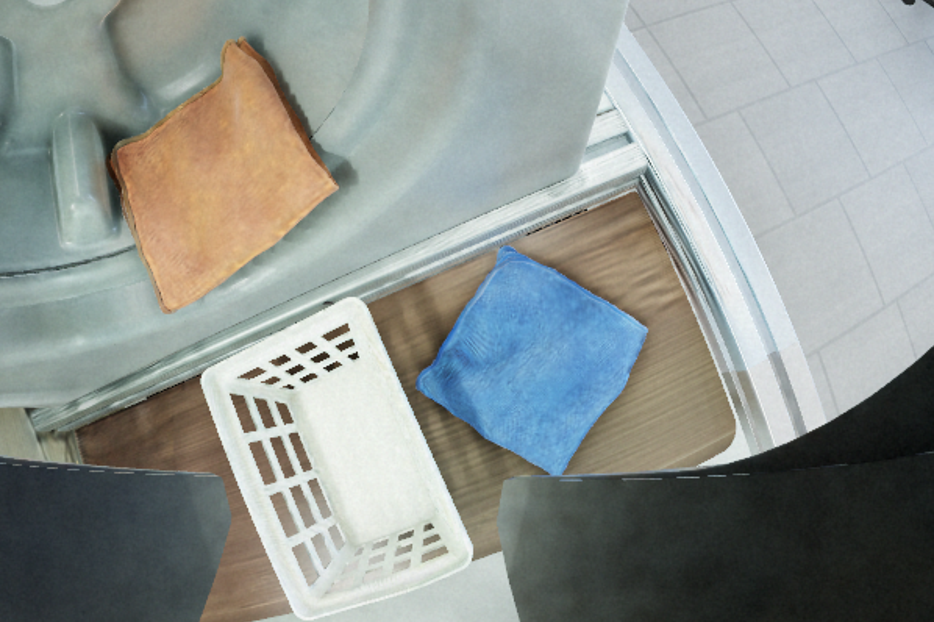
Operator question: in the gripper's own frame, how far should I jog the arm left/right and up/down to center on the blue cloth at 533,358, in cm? right by 8.7 cm / down by 8.2 cm
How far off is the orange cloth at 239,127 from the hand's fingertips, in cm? 19.0 cm
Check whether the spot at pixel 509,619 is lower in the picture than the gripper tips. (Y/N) Y
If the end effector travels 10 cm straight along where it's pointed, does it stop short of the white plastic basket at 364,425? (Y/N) Y
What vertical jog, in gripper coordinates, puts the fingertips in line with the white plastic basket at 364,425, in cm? down by 12.9 cm
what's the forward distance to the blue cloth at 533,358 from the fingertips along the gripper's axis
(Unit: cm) 19.1 cm
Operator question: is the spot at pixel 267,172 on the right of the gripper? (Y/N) N
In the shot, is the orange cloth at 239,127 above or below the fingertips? above
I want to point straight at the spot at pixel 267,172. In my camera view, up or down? up
